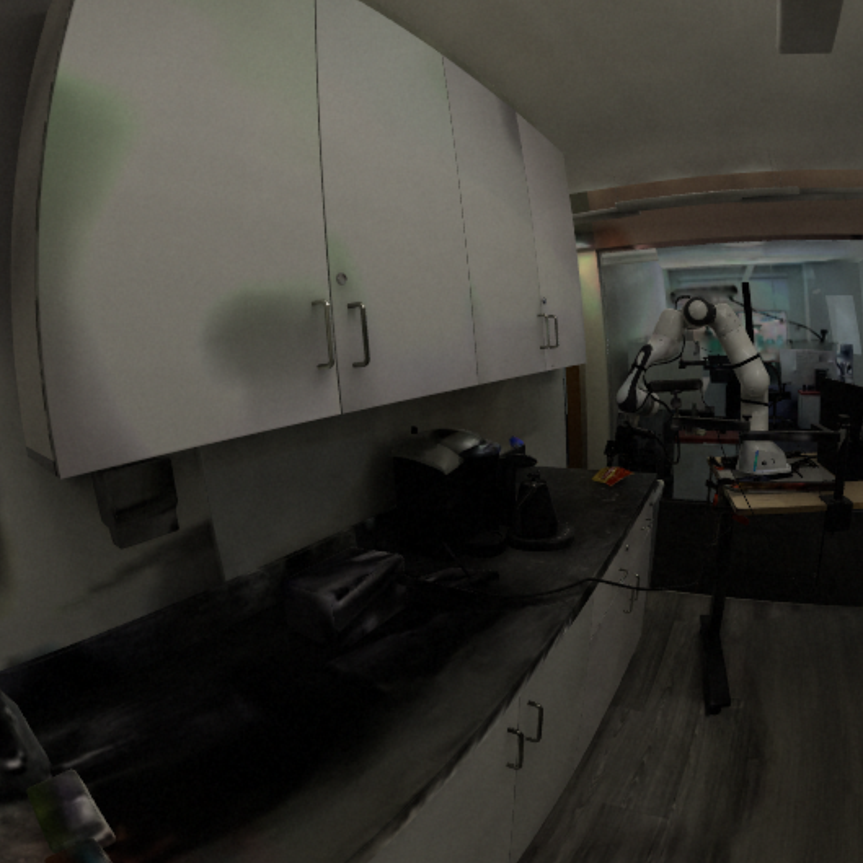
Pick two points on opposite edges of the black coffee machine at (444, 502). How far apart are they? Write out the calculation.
True size ≈ 35.6 cm
Edges: (423, 555), (474, 433)
Size in the image = √((474 - 423)² + (555 - 433)²) = 132 px
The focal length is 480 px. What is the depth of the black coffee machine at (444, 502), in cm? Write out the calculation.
Depth = focal length · true size / size in the image = 480 · 35.6 / 132 = 129.5 cm
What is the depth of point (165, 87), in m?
0.48
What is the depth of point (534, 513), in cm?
122.5
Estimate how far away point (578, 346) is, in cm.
177.5
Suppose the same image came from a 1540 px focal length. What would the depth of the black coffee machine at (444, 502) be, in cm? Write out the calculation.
Depth = focal length · true size / size in the image = 1540 · 35.6 / 132 = 415.3 cm
